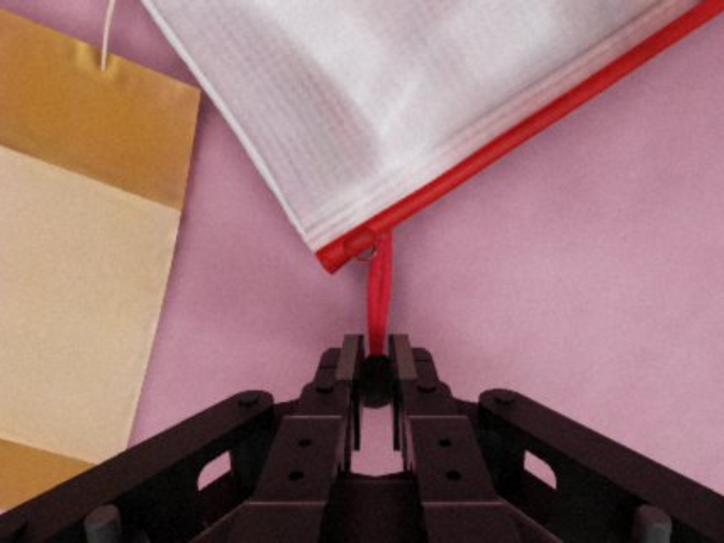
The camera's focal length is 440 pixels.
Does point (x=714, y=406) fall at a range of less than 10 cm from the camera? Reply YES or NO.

NO

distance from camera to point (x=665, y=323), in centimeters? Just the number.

17.4

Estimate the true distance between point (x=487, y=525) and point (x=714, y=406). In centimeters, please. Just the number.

18.6

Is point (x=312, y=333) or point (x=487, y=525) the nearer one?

point (x=487, y=525)

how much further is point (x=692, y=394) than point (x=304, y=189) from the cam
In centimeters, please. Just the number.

4.4

